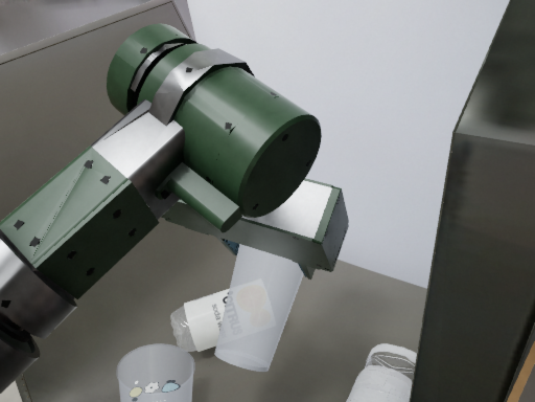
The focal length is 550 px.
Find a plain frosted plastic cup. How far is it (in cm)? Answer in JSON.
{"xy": [249, 324], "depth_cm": 50.0}
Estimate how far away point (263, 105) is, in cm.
22.9
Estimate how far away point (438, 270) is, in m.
0.203
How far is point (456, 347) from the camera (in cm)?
22.2
